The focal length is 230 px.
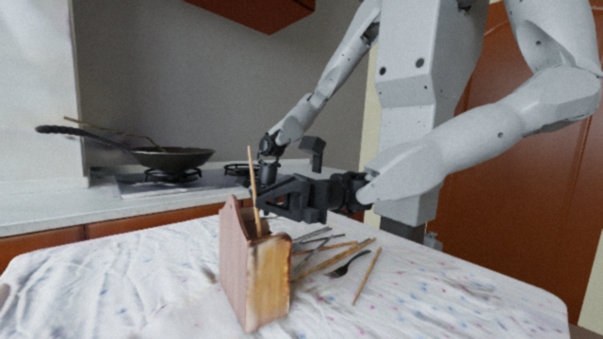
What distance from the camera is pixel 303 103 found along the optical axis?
967 millimetres

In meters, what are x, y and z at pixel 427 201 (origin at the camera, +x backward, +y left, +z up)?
(-0.760, -0.423, -0.109)

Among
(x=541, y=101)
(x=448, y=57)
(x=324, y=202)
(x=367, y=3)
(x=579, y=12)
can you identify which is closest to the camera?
(x=324, y=202)

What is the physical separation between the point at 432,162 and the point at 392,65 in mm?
430

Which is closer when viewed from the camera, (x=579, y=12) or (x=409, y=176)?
(x=409, y=176)

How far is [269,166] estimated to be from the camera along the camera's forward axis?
27.44 inches

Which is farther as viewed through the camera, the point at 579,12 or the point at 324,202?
the point at 579,12

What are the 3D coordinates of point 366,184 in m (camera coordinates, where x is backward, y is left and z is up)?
(-0.428, -0.124, -0.028)

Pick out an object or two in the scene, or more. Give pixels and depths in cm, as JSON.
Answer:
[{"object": "brown wooden utensil holder", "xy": [251, 297], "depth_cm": 31.7}, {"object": "wok", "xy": [199, 157], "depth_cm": 91.5}, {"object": "dark fork", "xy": [341, 270], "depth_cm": 48.6}]

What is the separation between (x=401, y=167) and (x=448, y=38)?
1.676 ft

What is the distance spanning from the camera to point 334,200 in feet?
1.284

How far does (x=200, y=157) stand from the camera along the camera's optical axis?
0.920 meters

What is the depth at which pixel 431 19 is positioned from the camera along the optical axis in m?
0.614

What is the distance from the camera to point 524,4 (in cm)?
50.4

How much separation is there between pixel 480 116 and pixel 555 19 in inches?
10.79

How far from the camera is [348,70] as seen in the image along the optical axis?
0.967 m

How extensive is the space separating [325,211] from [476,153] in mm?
305

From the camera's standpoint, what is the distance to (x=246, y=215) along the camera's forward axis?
441mm
